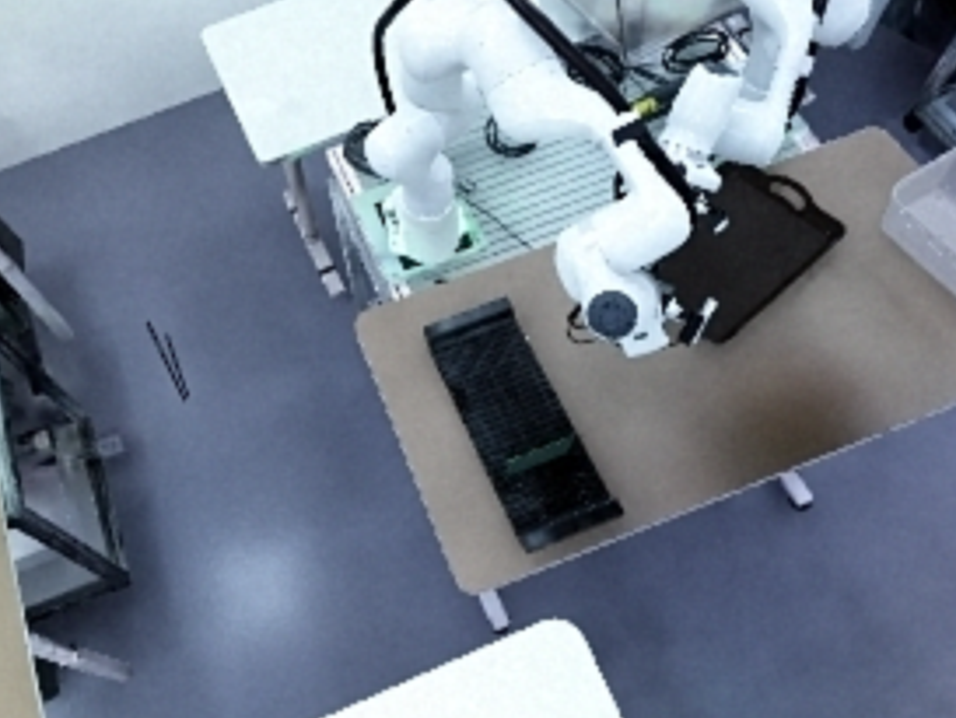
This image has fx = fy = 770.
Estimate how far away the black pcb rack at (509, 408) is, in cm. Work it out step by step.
True span ~ 47.7 cm
Edge pixels: (464, 312), (575, 535)
Apparent span = sqrt((575 - 464)**2 + (535 - 312)**2) = 249 px
Distance = focal length * true span / apparent span = 770 * 47.7 / 249 = 147.5 cm
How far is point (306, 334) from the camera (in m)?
2.685
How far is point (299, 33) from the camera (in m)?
2.180
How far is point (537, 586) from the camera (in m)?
2.257
